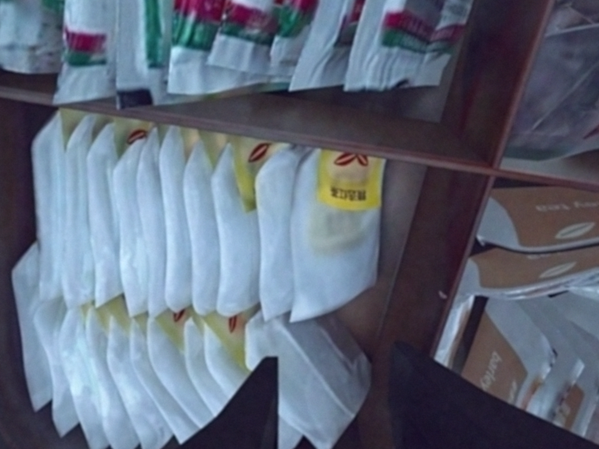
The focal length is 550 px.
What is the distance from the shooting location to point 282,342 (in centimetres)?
18.9

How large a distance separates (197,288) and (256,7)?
3.18 inches

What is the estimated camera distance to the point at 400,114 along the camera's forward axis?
7.13 inches

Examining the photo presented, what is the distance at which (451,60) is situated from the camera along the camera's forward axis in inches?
6.89

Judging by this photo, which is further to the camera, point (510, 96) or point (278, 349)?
point (278, 349)

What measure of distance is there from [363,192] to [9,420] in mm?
131

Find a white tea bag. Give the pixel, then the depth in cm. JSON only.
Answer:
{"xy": [344, 227], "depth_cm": 17.4}

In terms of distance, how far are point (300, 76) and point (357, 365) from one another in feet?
0.42

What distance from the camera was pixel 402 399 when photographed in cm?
9.9

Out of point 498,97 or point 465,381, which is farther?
point 498,97

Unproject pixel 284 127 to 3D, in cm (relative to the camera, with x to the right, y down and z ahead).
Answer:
(-0.4, -2.4, 13.9)

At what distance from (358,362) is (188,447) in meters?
0.15

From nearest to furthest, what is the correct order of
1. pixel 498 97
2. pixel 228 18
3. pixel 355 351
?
pixel 228 18 → pixel 498 97 → pixel 355 351

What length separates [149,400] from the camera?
18.3 cm

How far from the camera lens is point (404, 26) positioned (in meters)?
0.13

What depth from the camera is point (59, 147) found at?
14.9cm

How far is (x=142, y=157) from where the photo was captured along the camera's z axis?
147 millimetres

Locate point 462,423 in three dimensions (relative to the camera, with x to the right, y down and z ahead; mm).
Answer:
(21, 25, 69)
